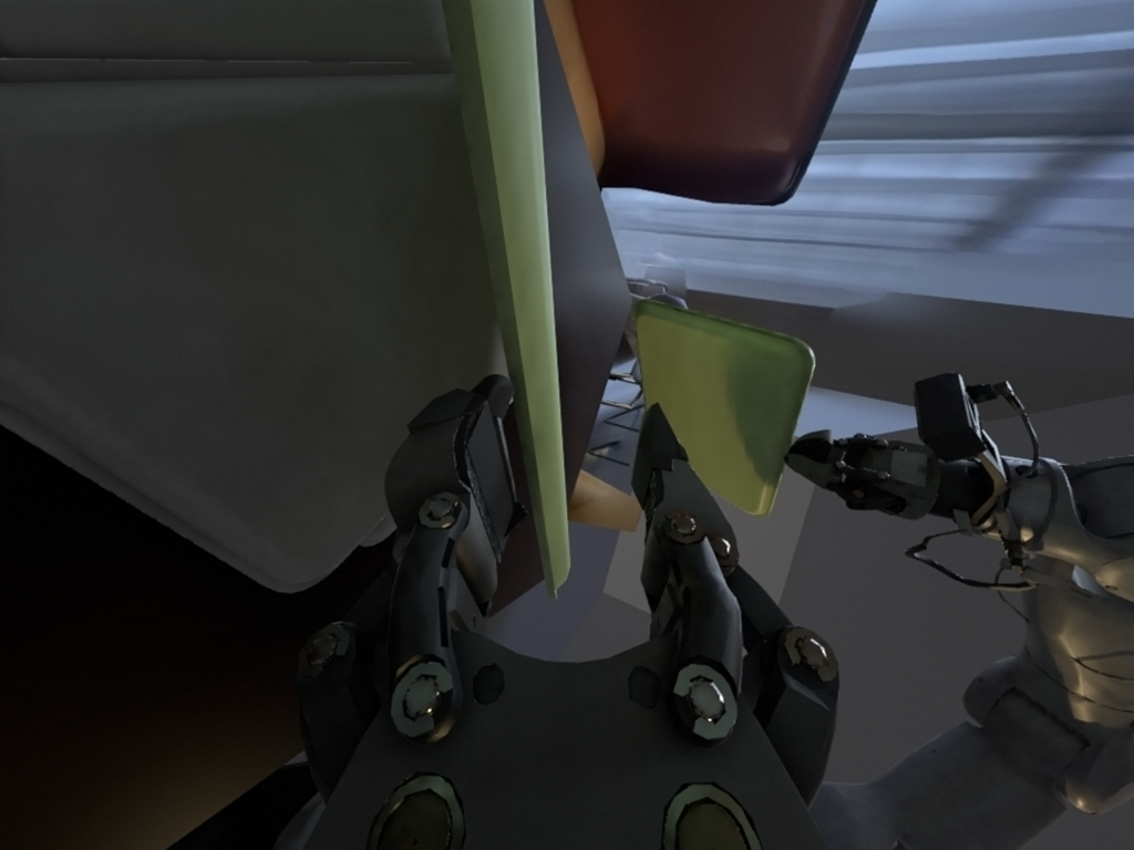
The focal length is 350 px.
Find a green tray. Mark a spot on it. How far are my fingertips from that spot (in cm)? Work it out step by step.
Where the fingertips would meet: at (577, 421), depth ≈ 13.1 cm
Green tray: at (713, 364), depth ≈ 39.0 cm
Forward = object depth − fingertip depth = 39.0 − 13.1 = 25.9 cm
Right of the fingertips ≈ 15.9 cm
Down from the fingertips ≈ -6.5 cm
Distance = √(forward² + right² + down²) = √(25.9² + 15.9² + (-6.5)²) = 31.1 cm
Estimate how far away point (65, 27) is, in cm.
9.5
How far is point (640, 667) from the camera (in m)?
0.060
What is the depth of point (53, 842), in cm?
14.8
